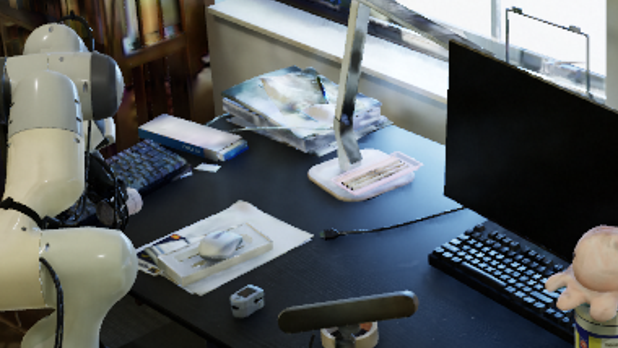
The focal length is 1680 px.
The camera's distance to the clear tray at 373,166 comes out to 3.43 metres.
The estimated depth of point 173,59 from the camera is 4.36 metres.
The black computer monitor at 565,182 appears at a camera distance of 2.84 metres.
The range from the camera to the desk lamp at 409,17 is 3.18 metres.
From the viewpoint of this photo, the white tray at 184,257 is 3.16 metres away.
